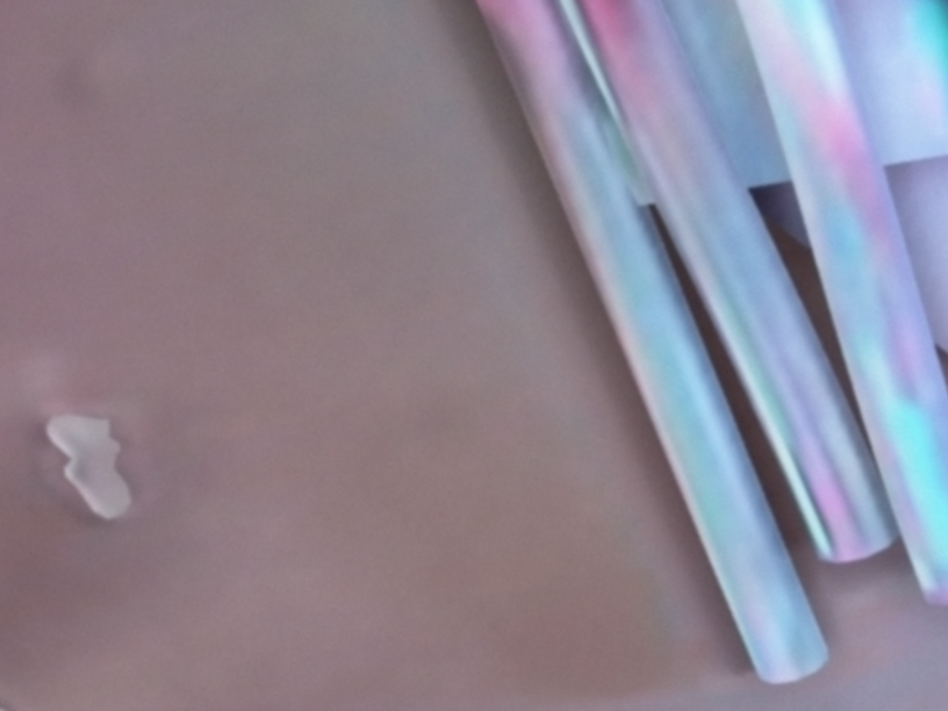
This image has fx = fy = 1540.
What left-right shift would put the TCP in line with pixel 871,21?

Around 35 mm right.

In the direction the gripper is pointing, how far off is pixel 632,144?

Still 87 mm.

How far does the arm still need to advance before the fingertips are even with pixel 871,21?

89 mm along the approach axis.

